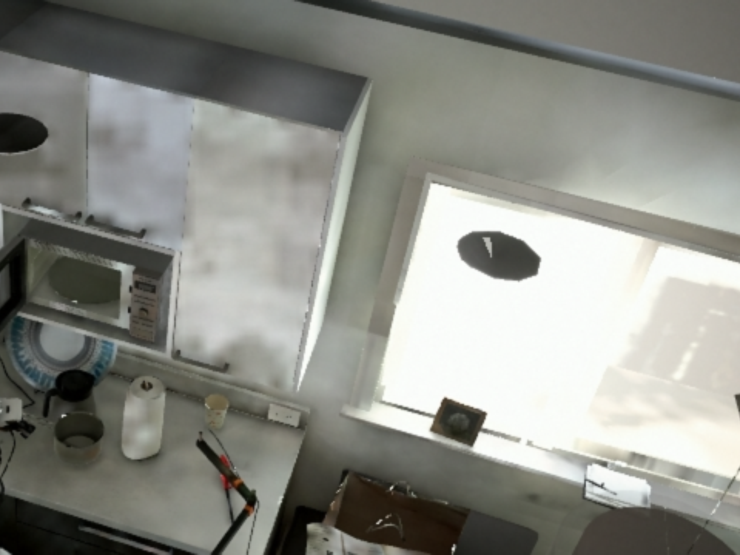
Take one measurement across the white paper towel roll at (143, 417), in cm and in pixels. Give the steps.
True size ≈ 13.6 cm
Edge pixels: (123, 416), (163, 419)
Size in the image = √((163 - 123)² + (419 - 416)²) = 40 px
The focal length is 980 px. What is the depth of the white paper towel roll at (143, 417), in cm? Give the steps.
Depth = focal length · true size / size in the image = 980 · 13.6 / 40 = 333.2 cm
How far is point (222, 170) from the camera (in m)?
2.645
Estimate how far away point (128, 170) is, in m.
2.726
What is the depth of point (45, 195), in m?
2.851
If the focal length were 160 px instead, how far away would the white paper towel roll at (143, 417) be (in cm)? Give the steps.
Depth = focal length · true size / size in the image = 160 · 13.6 / 40 = 54.4 cm
